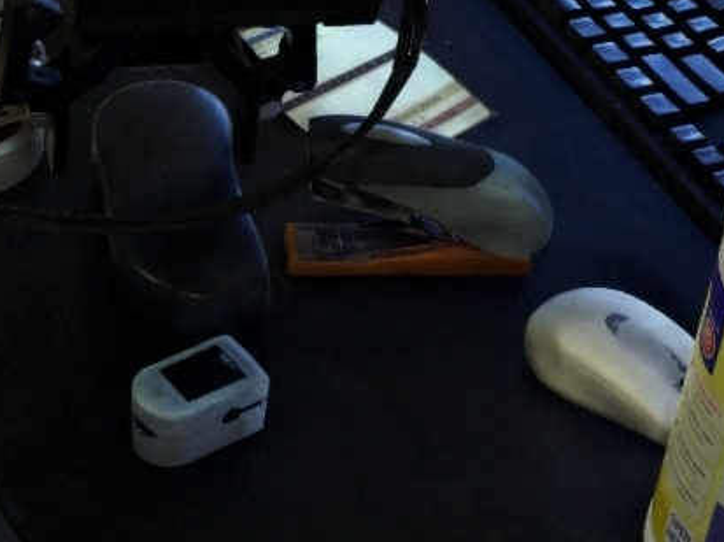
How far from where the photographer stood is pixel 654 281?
3.680 ft

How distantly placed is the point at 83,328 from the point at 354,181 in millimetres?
146

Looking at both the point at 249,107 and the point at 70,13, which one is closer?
the point at 70,13

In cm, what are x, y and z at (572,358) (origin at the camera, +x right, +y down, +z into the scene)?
(9.7, 4.0, 103.6)

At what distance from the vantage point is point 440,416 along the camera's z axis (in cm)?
103.6

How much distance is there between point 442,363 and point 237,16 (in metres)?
0.219

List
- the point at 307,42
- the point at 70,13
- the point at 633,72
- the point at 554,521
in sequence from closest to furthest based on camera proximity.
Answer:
the point at 70,13 → the point at 554,521 → the point at 307,42 → the point at 633,72

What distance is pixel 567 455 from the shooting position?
1026mm

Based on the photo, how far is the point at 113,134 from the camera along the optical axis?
1.093m

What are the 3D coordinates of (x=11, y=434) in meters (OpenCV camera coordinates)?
(-0.157, 0.073, 1.000)

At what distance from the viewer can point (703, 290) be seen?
1120 millimetres

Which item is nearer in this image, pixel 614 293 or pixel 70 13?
pixel 70 13

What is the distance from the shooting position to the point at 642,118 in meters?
1.182

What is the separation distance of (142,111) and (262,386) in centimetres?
18.4

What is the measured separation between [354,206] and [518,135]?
0.502ft

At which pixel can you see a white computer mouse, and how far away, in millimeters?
(619,381), 1028 millimeters

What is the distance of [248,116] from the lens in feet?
3.554

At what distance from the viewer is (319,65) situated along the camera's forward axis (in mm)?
1215
